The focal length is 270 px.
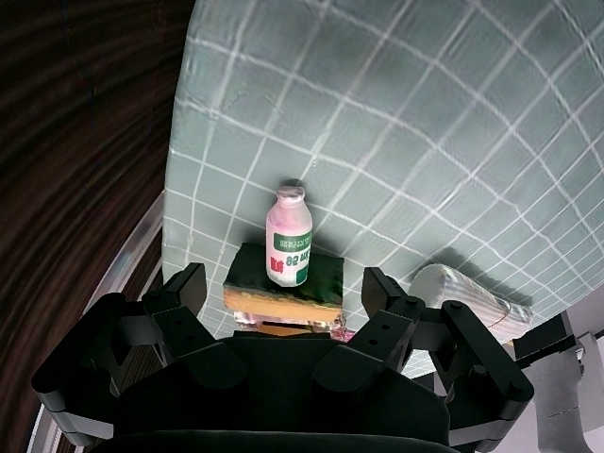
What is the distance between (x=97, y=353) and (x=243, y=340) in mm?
49

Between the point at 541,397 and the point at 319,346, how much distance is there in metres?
0.68

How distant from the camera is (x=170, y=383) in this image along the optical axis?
0.181 ft

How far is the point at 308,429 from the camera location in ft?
0.15

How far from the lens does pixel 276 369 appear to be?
0.07 m

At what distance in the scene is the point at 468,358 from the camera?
0.07 metres

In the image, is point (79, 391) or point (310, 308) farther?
point (310, 308)

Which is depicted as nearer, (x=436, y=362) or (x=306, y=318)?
(x=436, y=362)

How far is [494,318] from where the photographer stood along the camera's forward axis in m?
0.25

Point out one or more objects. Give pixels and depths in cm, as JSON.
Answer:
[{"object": "sponge", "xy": [250, 294], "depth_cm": 23.0}]

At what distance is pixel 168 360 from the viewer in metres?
0.08

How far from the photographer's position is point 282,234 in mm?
207

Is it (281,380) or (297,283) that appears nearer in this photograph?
(281,380)

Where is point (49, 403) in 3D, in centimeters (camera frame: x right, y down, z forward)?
(-6.4, 4.5, 3.8)

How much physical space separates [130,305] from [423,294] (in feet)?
0.80

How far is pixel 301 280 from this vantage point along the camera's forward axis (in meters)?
0.24

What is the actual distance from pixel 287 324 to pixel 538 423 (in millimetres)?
622

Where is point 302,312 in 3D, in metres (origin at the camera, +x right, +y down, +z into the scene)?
(0.000, 0.076, 0.233)
